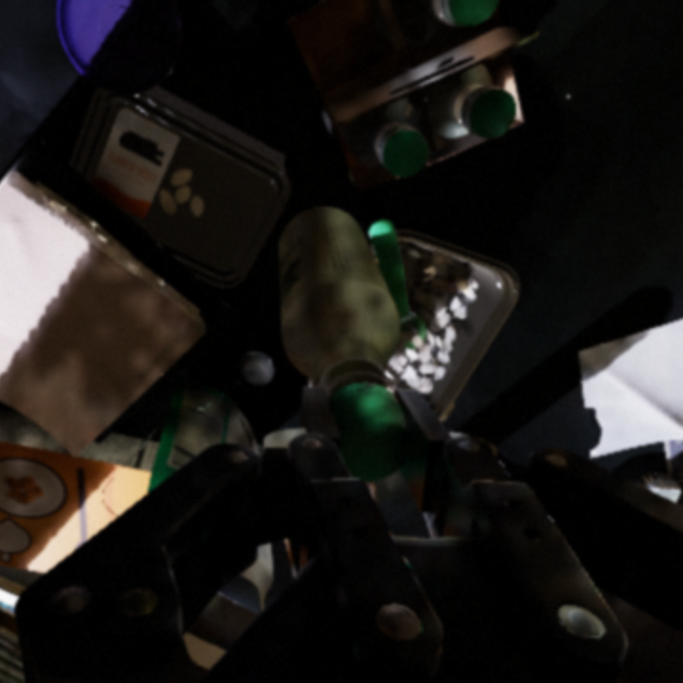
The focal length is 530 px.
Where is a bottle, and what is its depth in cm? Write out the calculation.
Position in the image: (334, 329)
Edge pixels: (280, 302), (392, 299)
Span in pixels = √((392 − 280)² + (302 − 299)²) = 112 px
Physical span ≈ 4.4 cm
Distance from the camera = focal length × physical span ÷ span in pixels = 530 × 4.4 ÷ 112 = 20.8 cm
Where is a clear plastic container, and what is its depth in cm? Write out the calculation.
Position in the image: (120, 160)
Edge pixels: (81, 129), (271, 232)
Span in pixels = √((271 − 81)² + (232 − 129)²) = 216 px
Physical span ≈ 17.6 cm
Distance from the camera = focal length × physical span ÷ span in pixels = 530 × 17.6 ÷ 216 = 43.2 cm
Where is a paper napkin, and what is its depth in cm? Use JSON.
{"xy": [661, 367], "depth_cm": 57.6}
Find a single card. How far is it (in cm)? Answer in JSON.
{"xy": [678, 458], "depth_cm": 64.6}
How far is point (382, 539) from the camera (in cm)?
8.7
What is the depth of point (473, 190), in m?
0.472
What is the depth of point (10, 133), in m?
0.435
